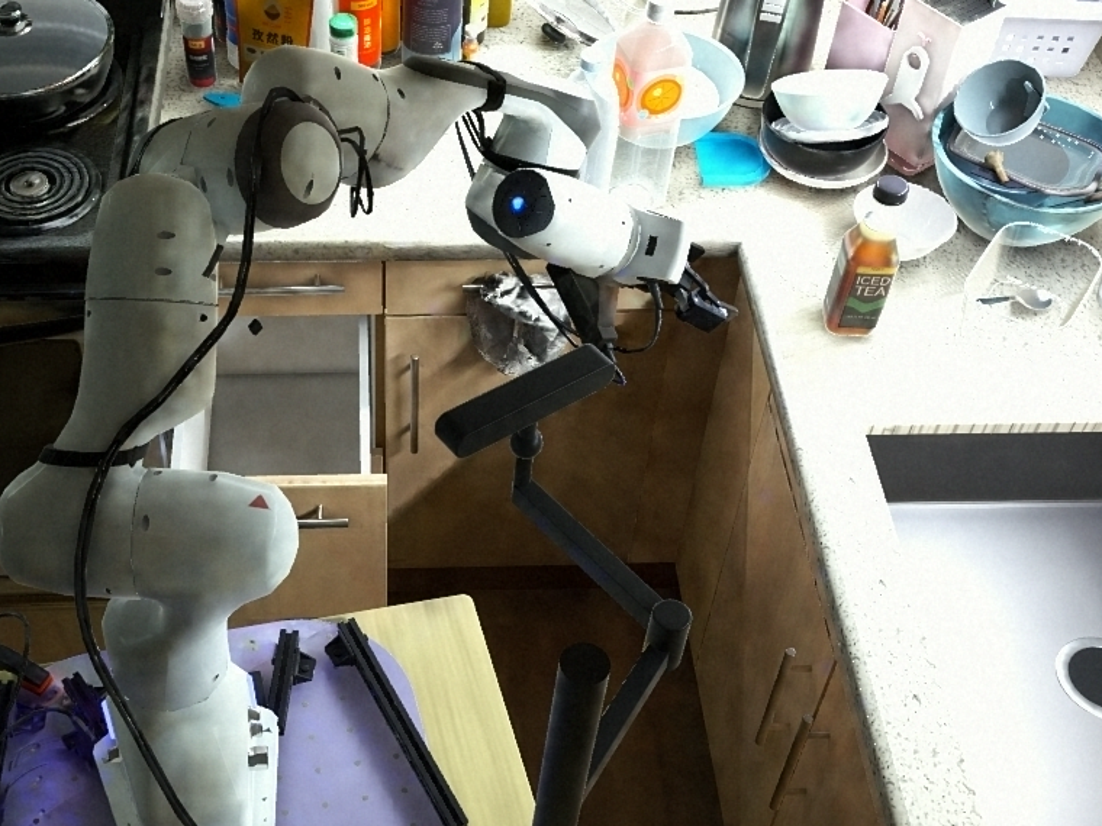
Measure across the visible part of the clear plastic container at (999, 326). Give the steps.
Physical span: about 13.4 cm
Edge pixels: (974, 266), (1072, 322)
Apparent span = sqrt((1072 - 974)^2 + (322 - 266)^2) = 113 px
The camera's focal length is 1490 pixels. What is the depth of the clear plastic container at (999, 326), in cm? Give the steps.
Distance from the camera = focal length * physical span / apparent span = 1490 * 13.4 / 113 = 176.7 cm
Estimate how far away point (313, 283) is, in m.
2.06
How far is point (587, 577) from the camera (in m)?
2.64
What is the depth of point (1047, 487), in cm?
186.2
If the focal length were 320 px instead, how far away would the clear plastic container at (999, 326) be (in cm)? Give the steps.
Distance from the camera = focal length * physical span / apparent span = 320 * 13.4 / 113 = 37.9 cm
